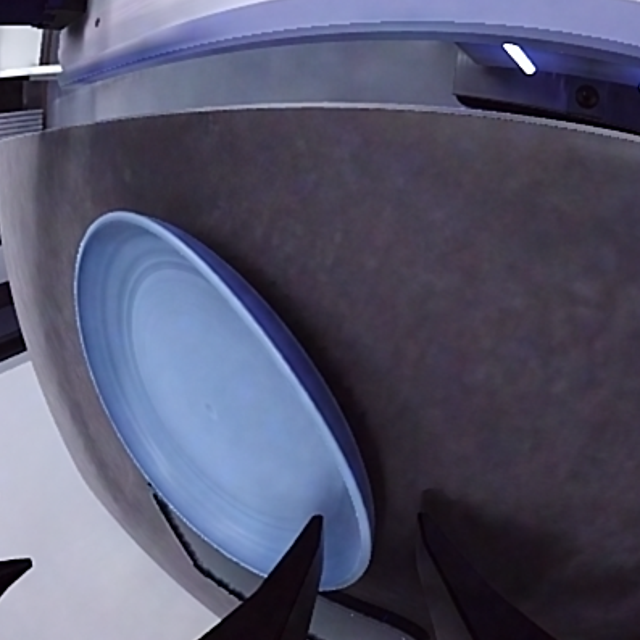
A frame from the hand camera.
Input: What is the depth separation between the blue plate @ 189,413 and the dark tray @ 342,637, the farther of the two? I need it in centimetres. Roughly is fine.
Output: Depth difference is 4 cm.
Input: Could you estimate how far the point at 639,163 is from the camera? I need it in centimetres. Roughly is fine.
Output: Somewhere near 6 cm.
Input: Please tell me the depth of the point at 442,519 as seen from the camera. I need it in centimetres. Roughly is fine.
Output: Estimated at 13 cm.
Input: Are the camera and the point at 548,623 separated by more than 28 cm?
Output: No.
